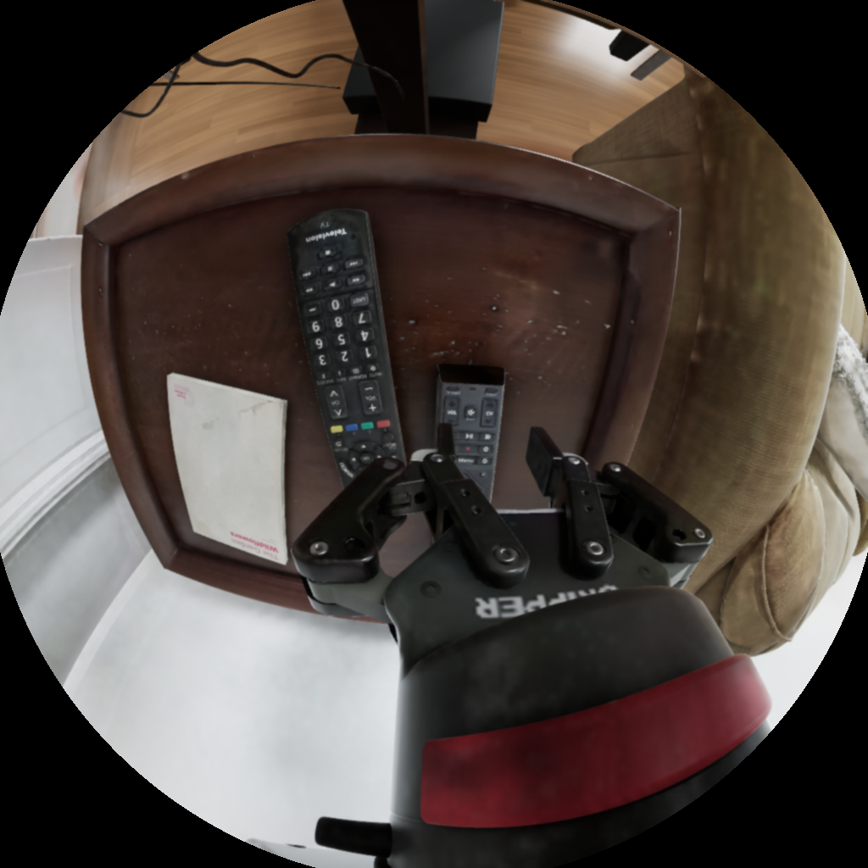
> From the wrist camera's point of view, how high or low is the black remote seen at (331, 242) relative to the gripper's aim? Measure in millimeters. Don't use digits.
up one hundred eleven millimetres
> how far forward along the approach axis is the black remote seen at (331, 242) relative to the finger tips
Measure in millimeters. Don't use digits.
twenty-seven millimetres
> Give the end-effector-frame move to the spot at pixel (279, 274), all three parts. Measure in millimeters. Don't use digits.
left one hundred thirty-seven millimetres, up one hundred millimetres, forward fifty millimetres
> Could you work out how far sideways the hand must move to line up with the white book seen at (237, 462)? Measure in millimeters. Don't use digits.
left two hundred millimetres
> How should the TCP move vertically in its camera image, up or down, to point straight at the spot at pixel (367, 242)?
up
